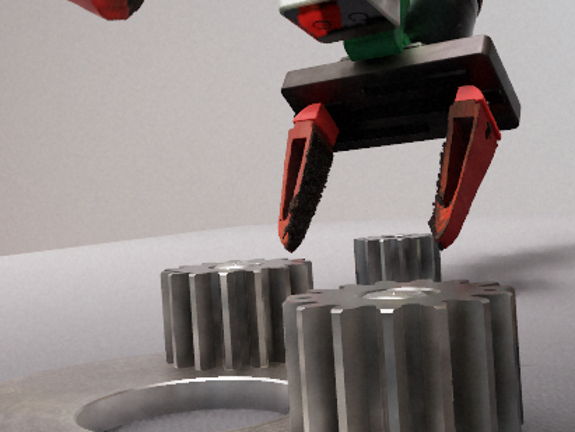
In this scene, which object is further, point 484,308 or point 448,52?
point 448,52

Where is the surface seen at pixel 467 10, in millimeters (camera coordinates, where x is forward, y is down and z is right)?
(439, -103, 90)

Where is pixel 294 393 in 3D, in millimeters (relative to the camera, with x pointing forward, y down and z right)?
(160, 32, 1)

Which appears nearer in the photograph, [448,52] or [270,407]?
[270,407]

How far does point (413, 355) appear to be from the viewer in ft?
0.486

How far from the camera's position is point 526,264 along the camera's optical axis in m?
0.518

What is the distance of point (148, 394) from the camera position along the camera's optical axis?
21.9 cm

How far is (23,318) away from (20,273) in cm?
30.2

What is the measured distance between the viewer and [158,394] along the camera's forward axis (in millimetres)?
220

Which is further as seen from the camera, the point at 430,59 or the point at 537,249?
the point at 537,249

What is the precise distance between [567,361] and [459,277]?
0.745ft

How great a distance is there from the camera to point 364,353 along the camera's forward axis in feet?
0.490

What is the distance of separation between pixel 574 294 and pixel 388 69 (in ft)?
0.426

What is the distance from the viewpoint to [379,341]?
14.5 cm

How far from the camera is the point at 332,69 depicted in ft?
1.394

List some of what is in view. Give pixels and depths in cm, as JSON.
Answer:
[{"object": "silver planetary gear", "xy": [460, 389], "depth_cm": 15.0}]

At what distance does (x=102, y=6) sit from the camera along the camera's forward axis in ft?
0.463

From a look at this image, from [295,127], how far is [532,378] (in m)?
0.224
